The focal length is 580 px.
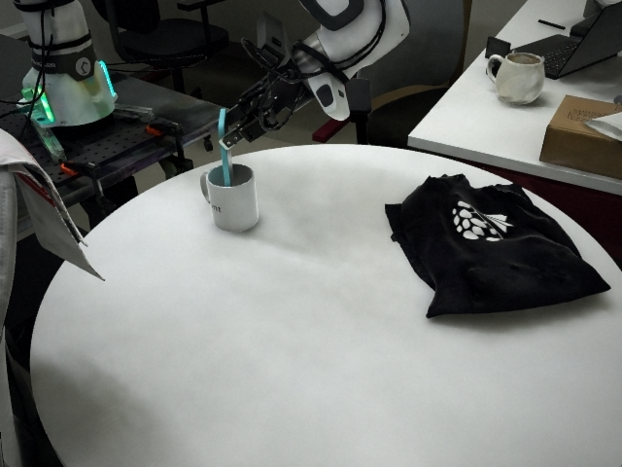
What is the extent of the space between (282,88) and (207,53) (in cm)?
187.5

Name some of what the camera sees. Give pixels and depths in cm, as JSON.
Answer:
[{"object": "phone", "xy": [227, 171], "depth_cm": 97.1}, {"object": "large white mug", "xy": [512, 84], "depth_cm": 141.2}, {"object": "long brown cardboard box", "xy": [604, 159], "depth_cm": 114.8}, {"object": "white envelope", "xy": [606, 123], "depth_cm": 113.6}]

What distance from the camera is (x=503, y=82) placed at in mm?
1427

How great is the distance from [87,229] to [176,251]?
1500 millimetres

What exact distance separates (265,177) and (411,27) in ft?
3.270

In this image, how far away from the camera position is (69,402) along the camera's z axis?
74.7 cm

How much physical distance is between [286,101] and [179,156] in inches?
17.07

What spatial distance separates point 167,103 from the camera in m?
1.403

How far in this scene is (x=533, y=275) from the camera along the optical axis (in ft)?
2.793

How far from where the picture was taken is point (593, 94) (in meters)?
1.490

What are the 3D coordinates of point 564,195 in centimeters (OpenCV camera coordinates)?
(52.7, -8.0, 121.7)

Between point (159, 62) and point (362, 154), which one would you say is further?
point (159, 62)

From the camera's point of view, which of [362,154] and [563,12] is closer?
[362,154]

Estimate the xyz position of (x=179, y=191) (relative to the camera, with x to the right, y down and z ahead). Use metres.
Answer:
(-0.260, -0.083, 1.152)

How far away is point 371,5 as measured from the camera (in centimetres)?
82.3

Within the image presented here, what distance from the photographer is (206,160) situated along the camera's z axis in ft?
9.112

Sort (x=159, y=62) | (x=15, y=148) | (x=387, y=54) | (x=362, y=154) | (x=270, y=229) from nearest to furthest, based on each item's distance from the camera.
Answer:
(x=15, y=148) → (x=270, y=229) → (x=362, y=154) → (x=387, y=54) → (x=159, y=62)

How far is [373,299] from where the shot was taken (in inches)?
35.04
